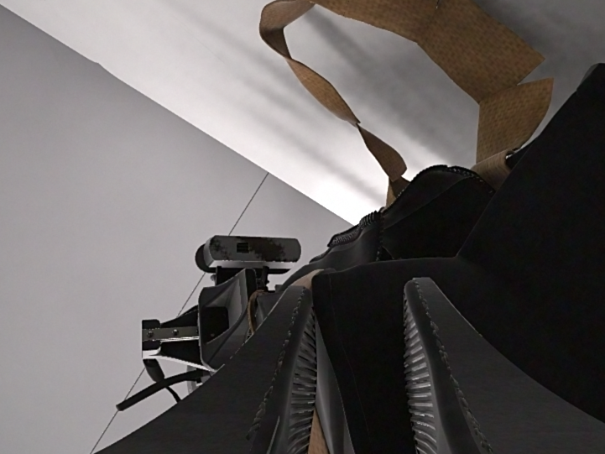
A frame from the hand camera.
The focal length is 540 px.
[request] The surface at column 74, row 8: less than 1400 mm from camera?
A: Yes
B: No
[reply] A
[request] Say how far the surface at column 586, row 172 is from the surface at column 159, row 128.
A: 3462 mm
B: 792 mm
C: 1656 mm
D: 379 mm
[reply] B
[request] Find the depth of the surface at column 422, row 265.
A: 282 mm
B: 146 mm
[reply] B
